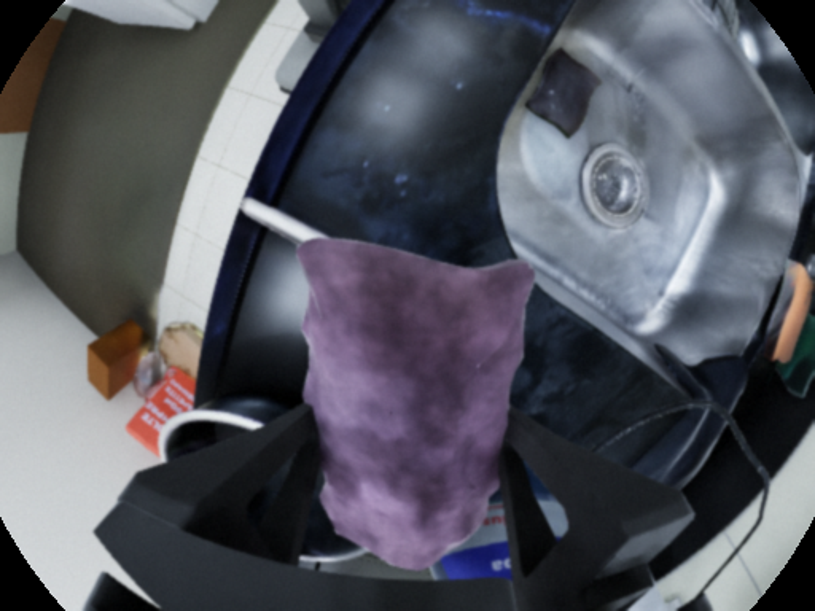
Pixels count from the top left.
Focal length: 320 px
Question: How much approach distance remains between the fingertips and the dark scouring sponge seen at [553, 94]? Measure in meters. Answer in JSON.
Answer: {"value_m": 0.277}

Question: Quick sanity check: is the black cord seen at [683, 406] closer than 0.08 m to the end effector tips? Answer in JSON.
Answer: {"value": false}

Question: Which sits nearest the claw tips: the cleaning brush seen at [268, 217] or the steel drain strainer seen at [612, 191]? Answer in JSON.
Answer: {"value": "cleaning brush"}

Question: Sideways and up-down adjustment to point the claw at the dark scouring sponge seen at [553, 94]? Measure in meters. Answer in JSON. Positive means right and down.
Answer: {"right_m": 0.163, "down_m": -0.205}

